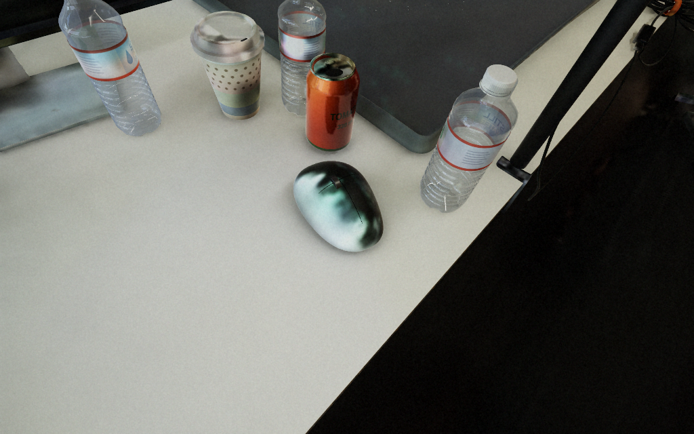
[request] What's the camera's distance to the red drink can located at (322, 89) (cm)?
[reply] Roughly 45.1 cm
[request] I'm trying to figure out if the computer mouse located at (327, 209) or the paper cup located at (238, 90) is closer to the camera. Which?
[reply] The computer mouse
[request] Would the water bottle located at (118, 84) be more than 76 cm from the camera in this shot?
[reply] No
[request] Does the spot at (397, 116) appear deeper in the image than the spot at (343, 36)?
[reply] No
[request] The spot at (214, 363) closer than 30 cm to the lens?
[reply] No
[request] Along the viewing direction, how far away is the spot at (84, 60) (cm)?
[reply] Roughly 42.4 cm
[request] So how far away from us is the spot at (474, 266) in this picture (cm)?
[reply] Roughly 130.8 cm
[request] If I'm looking through this camera, how far away is the spot at (89, 159) (cm)?
[reply] Roughly 50.1 cm
